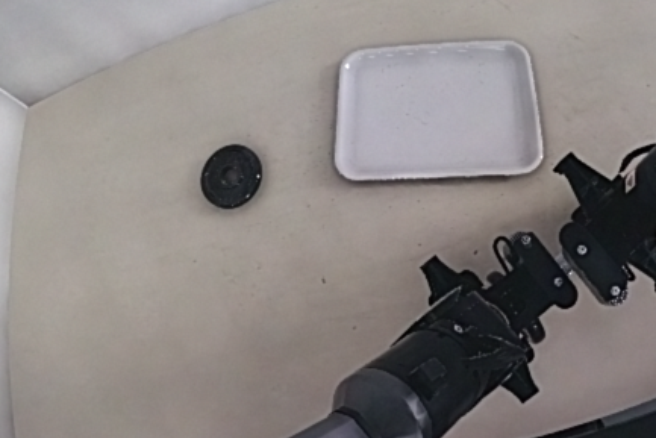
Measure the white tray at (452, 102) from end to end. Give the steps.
Physical span ≈ 26.3 cm
Edges: (338, 114), (537, 106)
Span in pixels = √((537 - 338)² + (114 - 106)²) = 199 px
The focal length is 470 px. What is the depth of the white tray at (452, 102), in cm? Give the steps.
Distance from the camera = focal length · physical span / span in pixels = 470 · 26.3 / 199 = 62.1 cm
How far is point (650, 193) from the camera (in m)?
0.320
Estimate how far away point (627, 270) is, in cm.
34.7
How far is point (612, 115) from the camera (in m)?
0.553
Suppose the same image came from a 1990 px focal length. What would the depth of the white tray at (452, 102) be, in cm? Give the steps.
Distance from the camera = focal length · physical span / span in pixels = 1990 · 26.3 / 199 = 263.0 cm
